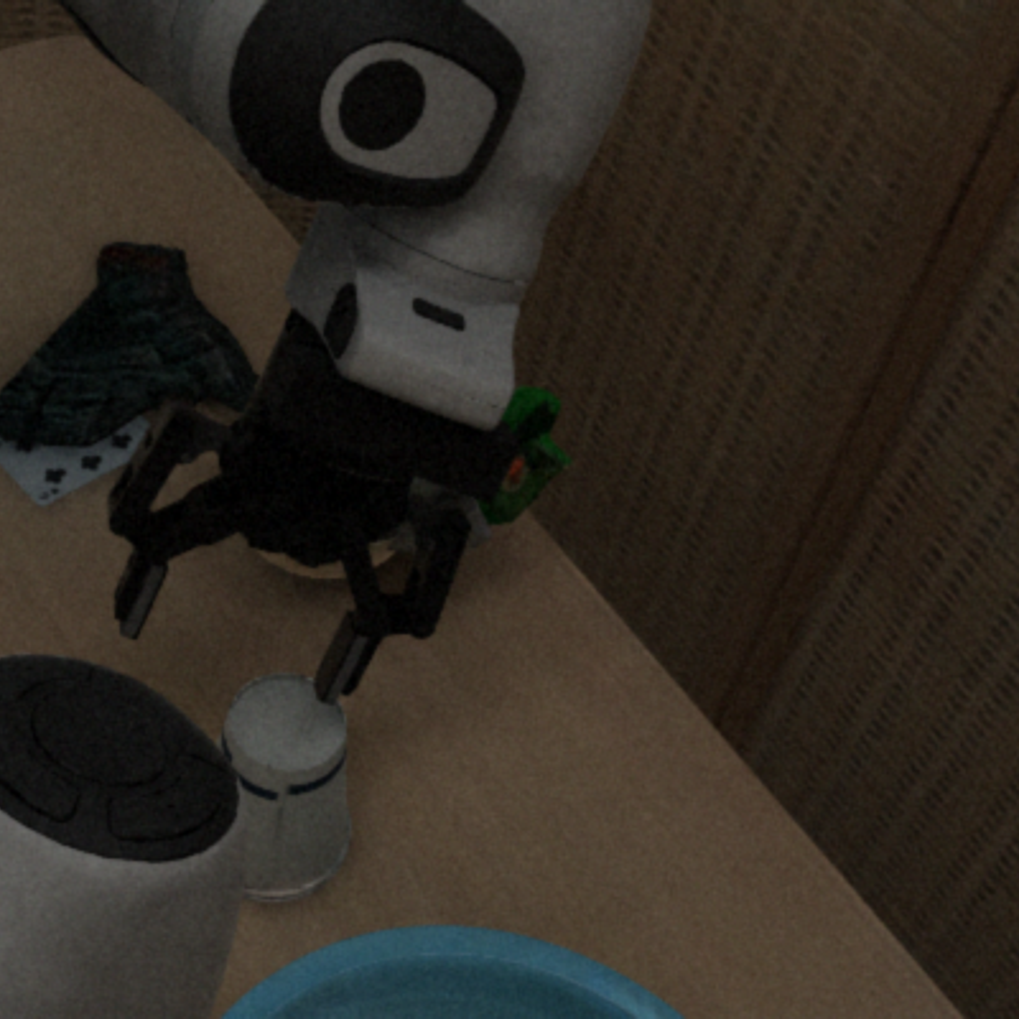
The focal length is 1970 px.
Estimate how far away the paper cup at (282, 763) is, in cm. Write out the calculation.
Real size ≈ 11.0 cm
Edges: (278, 672), (289, 896)
Size in the image = √((289 − 278)² + (896 − 672)²) = 224 px
Depth = focal length × real size / size in the image = 1970 × 11.0 / 224 = 96.7 cm
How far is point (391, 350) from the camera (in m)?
0.702
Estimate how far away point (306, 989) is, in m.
0.798
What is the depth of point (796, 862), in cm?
97.1
